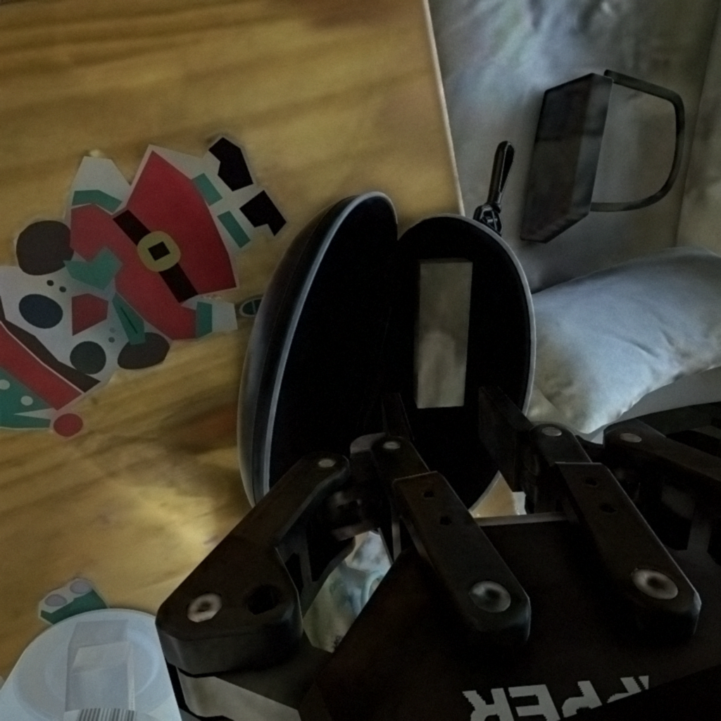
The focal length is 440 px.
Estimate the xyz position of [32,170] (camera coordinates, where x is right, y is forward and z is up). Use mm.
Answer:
(-129, 175, 75)

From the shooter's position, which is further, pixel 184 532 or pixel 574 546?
pixel 184 532

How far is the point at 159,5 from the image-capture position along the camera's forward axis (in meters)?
0.17

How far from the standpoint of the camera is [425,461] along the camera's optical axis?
0.829 feet

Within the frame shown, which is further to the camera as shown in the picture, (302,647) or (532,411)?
(532,411)

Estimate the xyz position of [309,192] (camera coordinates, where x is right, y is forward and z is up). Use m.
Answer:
(-0.024, 0.205, 0.077)

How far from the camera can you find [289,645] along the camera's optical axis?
0.07m

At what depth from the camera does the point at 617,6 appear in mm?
797

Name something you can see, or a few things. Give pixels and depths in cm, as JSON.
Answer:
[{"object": "wooden block", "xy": [438, 388], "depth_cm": 22.9}]

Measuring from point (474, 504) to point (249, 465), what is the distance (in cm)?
11.1

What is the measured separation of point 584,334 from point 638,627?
2.338 ft

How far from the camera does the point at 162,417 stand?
21.8cm

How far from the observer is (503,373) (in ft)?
0.74

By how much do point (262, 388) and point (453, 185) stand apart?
14.1 cm

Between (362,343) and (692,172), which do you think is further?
(692,172)

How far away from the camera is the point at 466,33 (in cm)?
74.2

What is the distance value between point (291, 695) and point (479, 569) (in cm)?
3.5

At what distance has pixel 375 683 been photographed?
2.49 inches
